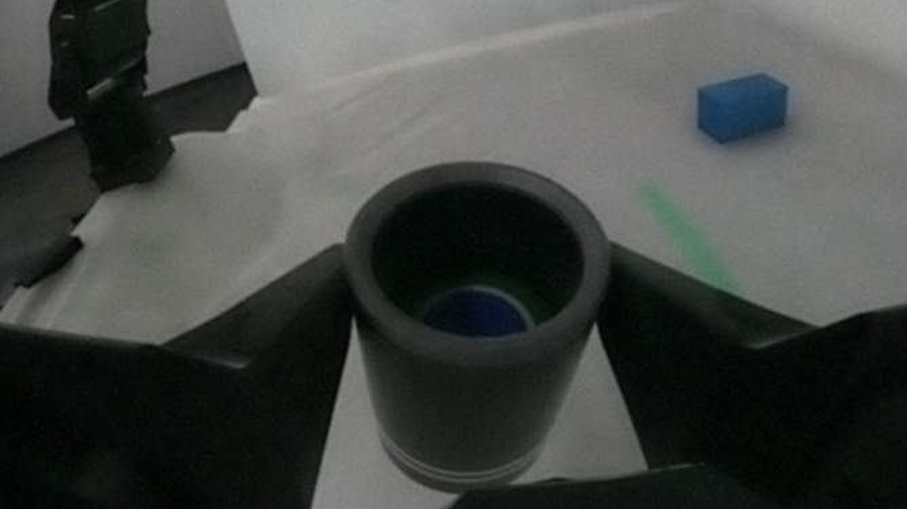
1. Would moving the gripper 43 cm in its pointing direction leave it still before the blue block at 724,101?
no
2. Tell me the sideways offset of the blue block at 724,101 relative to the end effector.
right by 23.9 cm
